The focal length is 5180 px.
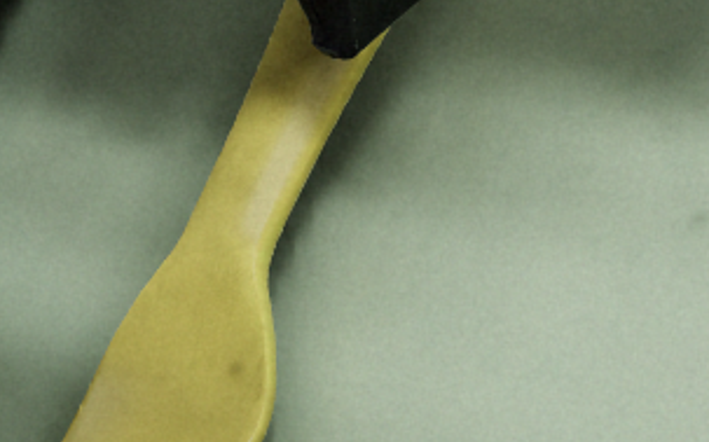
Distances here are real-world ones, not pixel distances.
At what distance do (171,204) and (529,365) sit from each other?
5.7 cm

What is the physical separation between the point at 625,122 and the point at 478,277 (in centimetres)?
2.6

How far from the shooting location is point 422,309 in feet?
2.084

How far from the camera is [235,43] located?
0.662 meters

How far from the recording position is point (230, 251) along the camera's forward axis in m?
0.636

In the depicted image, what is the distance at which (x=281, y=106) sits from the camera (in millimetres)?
640

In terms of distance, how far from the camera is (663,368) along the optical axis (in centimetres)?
61.9

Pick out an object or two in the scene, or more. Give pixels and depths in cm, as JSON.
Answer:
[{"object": "yellow fork", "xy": [190, 370], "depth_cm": 64.0}]

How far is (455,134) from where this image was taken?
0.643 m

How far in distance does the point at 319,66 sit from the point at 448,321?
3.6 cm

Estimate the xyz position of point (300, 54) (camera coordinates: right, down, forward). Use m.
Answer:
(-0.007, -0.021, 0.642)

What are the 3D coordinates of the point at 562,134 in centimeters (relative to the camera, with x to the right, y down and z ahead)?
(2.6, -1.1, 63.7)

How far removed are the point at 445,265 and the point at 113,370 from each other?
44 millimetres

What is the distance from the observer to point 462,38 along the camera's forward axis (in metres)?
0.648

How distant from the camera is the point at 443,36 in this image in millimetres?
650
